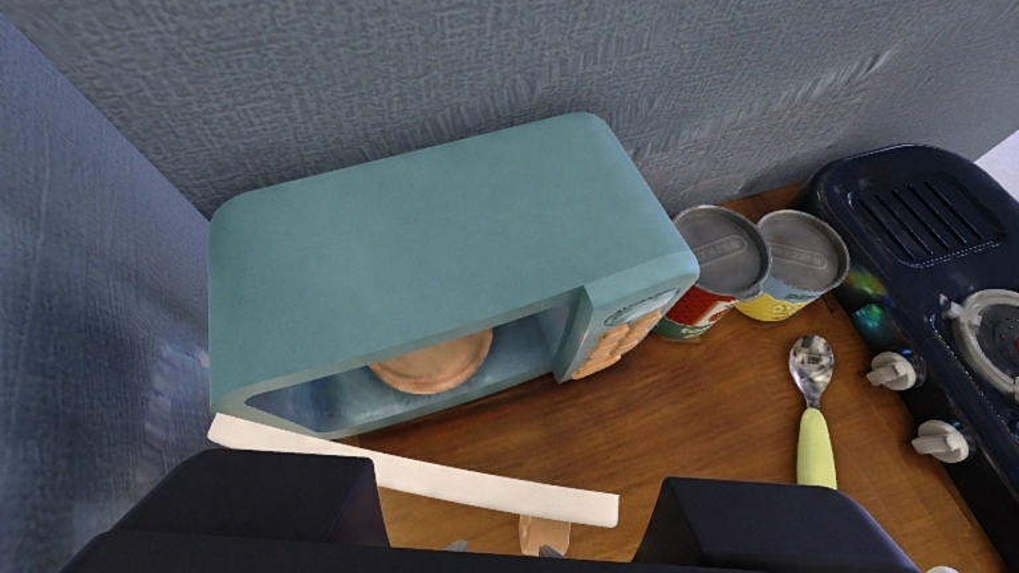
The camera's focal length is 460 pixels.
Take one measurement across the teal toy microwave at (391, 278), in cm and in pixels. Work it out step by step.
Physical size ≈ 23.1 cm
Endpoints: (211, 218), (622, 355)
Size in pixels = √((622 − 211)² + (355 − 218)²) = 433 px
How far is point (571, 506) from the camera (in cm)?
16.2
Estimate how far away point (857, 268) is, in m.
0.34
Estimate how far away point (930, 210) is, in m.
0.36
